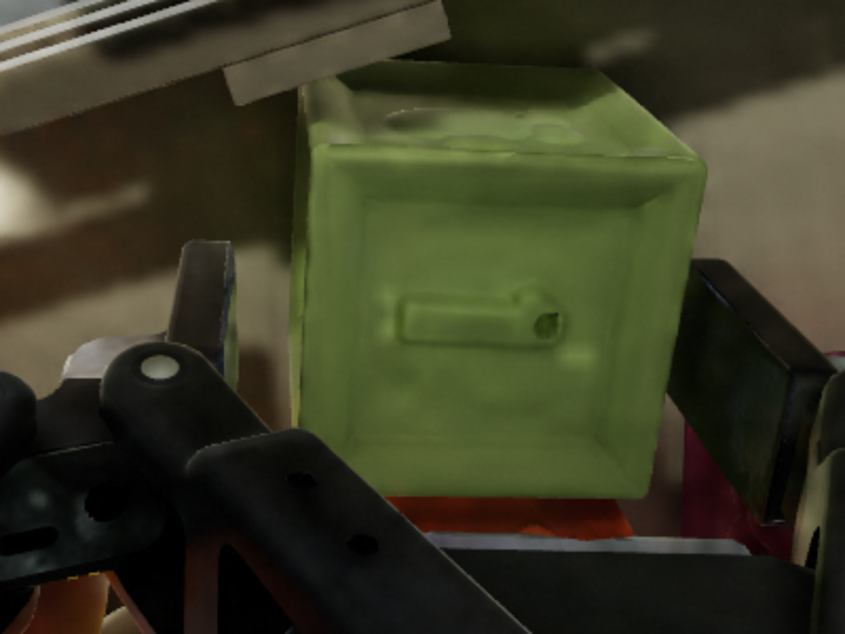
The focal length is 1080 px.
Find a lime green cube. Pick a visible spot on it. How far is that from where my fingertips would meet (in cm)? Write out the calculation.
Where the fingertips would meet: pixel (445, 285), depth ≈ 17.1 cm
Lime green cube: pixel (539, 212), depth ≈ 15.0 cm
Forward = object depth - fingertip depth = 15.0 - 17.1 = -2.1 cm
Right of the fingertips ≈ 1.0 cm
Down from the fingertips ≈ -1.3 cm
Total distance = √(forward² + right² + down²) = √((-2.1)² + 1.0² + (-1.3)²) = 2.7 cm
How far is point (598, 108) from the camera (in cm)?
17.4
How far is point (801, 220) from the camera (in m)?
0.204
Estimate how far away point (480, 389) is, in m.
0.159
